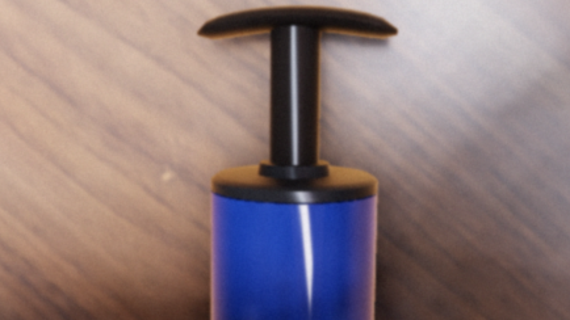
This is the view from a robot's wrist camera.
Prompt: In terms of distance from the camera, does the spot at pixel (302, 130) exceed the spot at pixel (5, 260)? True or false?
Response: false

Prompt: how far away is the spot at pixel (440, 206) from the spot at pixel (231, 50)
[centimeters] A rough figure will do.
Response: 6 cm

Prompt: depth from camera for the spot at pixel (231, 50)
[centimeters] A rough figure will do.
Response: 17 cm

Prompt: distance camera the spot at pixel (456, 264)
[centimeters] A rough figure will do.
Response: 16 cm

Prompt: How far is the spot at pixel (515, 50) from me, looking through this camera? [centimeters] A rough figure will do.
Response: 15 cm

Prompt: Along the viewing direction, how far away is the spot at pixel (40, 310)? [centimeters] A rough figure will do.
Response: 18 cm

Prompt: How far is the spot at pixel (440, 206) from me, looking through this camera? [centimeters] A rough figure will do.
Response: 16 cm

